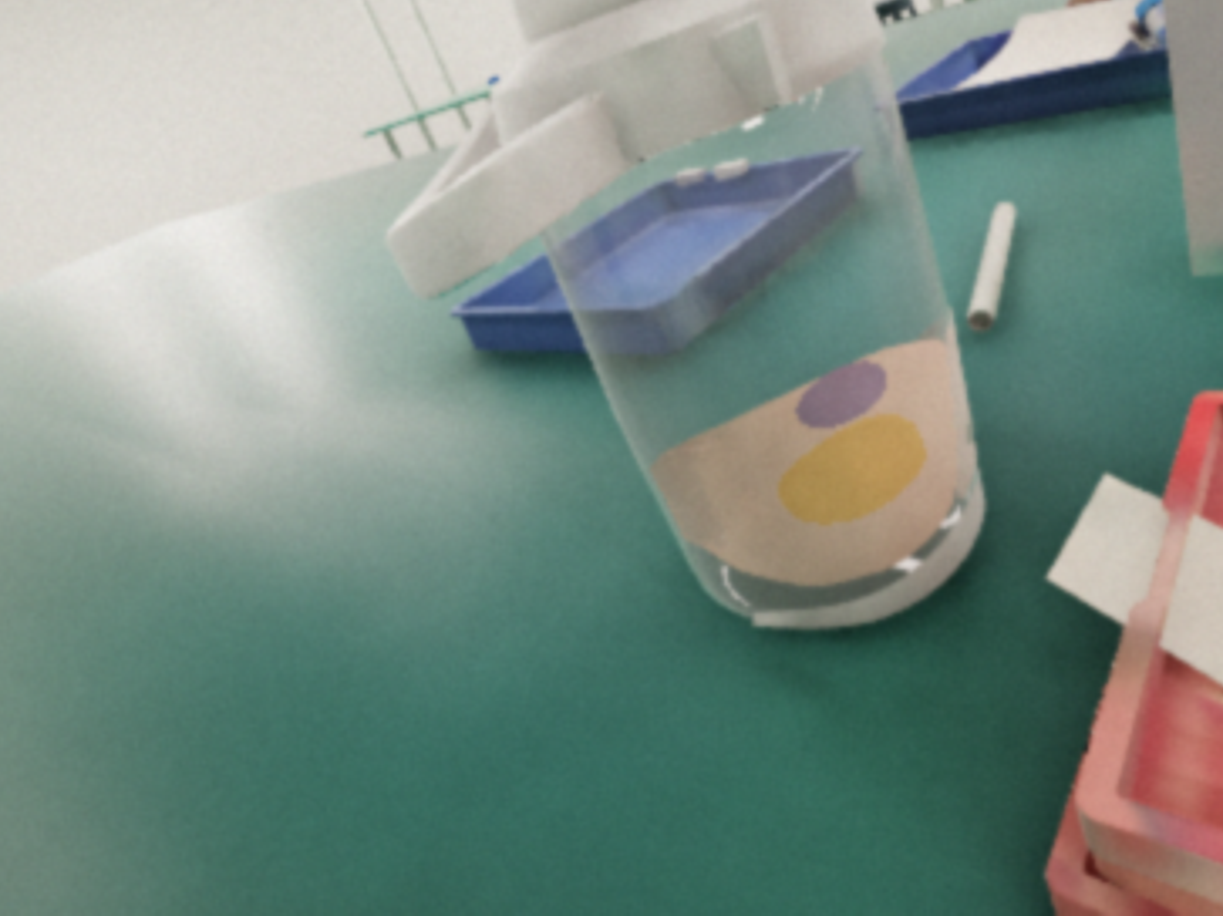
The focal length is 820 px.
| object width the clear bottle @ (736, 368) | 7.4 cm |
| more remote of the clear bottle @ (736, 368) and the white stick @ (985, 298) | the white stick |
